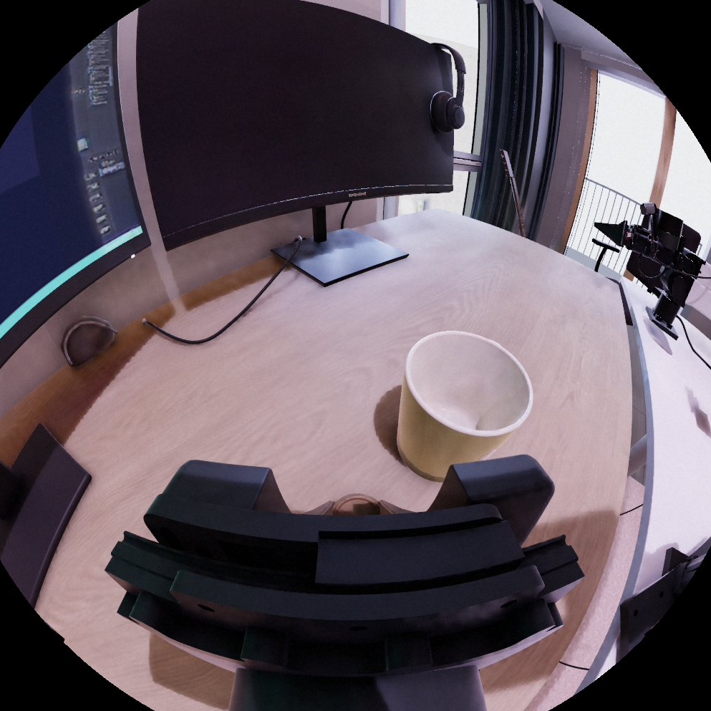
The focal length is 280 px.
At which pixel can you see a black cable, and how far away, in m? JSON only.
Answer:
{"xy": [238, 316], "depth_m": 0.320}

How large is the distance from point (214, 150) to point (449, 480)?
339 mm

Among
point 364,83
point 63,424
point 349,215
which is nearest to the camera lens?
point 63,424

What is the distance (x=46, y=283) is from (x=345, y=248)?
43.3 cm

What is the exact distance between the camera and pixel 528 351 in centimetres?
28.9

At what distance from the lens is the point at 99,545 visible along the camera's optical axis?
117 mm

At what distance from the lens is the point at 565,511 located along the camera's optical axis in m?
0.153

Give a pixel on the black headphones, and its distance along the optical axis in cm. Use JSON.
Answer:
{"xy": [442, 105], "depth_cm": 33.3}

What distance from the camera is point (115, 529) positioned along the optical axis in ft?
0.431

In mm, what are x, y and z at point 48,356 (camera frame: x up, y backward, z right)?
(-3, -237, -460)

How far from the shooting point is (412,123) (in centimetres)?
34.9

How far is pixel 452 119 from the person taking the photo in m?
0.351

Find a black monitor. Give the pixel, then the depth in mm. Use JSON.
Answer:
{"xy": [316, 71], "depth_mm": 220}

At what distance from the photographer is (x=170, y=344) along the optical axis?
290 millimetres

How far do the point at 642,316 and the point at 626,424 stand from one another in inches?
15.81

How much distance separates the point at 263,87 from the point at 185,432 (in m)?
0.372

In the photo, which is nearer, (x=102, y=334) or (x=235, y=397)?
(x=235, y=397)

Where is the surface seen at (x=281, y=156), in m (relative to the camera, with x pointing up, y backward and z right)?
(0.237, -0.267, -0.088)

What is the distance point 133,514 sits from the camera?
0.475 ft

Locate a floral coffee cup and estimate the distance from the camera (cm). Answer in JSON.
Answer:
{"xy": [475, 397], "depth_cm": 20.4}

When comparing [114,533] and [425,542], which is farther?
[114,533]
